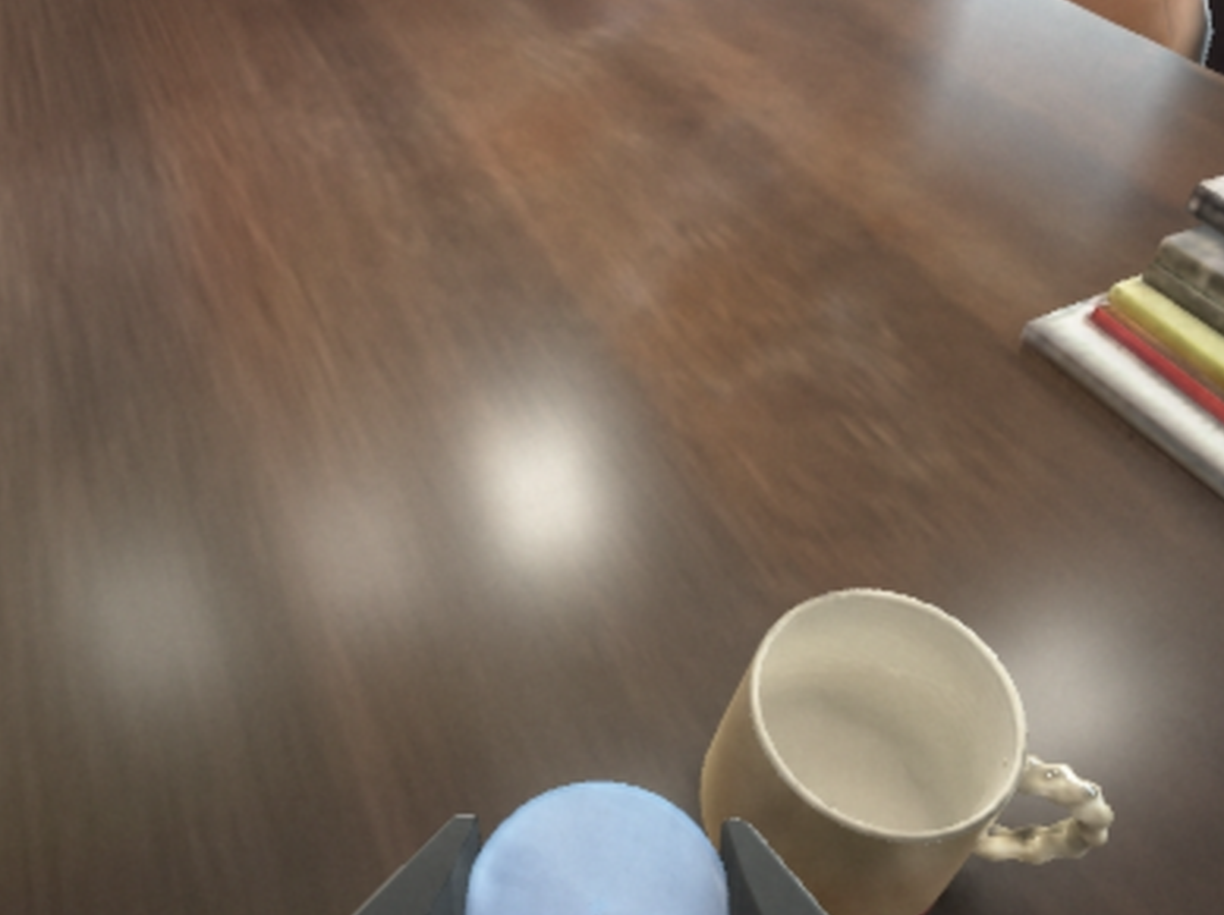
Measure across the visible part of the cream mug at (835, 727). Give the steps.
Physical size ≈ 9.1 cm
Edge pixels: (764, 636), (953, 879)
Size in the image = √((953 − 764)² + (879 − 636)²) = 308 px
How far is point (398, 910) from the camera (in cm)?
8.1
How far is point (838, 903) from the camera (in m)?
0.274
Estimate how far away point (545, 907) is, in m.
0.098
